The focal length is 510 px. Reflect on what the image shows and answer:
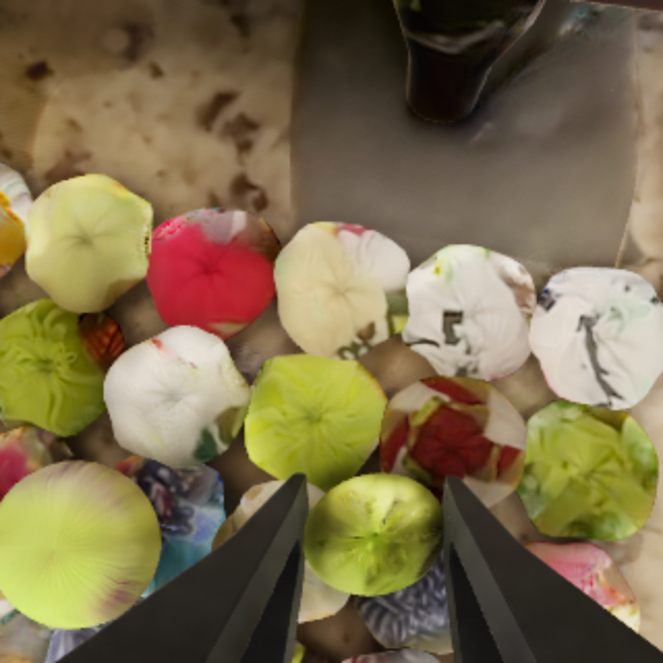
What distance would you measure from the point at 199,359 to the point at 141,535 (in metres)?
0.046

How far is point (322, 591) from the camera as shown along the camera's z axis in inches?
4.59

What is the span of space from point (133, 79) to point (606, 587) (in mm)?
188

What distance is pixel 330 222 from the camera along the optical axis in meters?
0.141

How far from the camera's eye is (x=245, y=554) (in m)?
0.076

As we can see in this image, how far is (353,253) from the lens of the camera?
0.137m

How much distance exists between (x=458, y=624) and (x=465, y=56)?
0.126 m

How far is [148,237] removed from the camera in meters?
0.145

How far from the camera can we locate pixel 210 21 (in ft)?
0.541

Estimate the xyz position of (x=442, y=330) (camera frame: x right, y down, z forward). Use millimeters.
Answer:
(29, 1, 130)

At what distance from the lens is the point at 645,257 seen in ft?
0.448

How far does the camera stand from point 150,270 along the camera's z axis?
5.60 inches

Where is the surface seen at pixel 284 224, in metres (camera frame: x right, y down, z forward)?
(-0.012, -0.028, 0.148)

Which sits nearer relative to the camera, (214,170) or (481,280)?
(481,280)

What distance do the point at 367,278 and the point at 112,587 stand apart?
9.1cm
